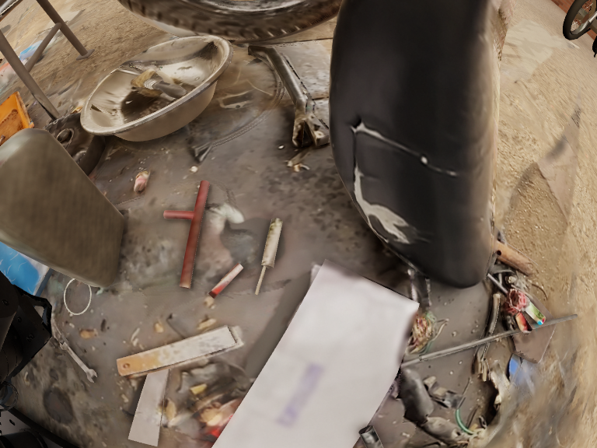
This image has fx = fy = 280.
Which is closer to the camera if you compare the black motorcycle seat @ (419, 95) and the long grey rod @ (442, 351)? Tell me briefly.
The black motorcycle seat is closer.
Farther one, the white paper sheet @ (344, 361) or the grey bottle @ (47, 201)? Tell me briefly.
The white paper sheet is further.
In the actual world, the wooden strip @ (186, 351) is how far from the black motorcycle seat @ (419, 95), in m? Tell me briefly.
Close to 0.353 m.
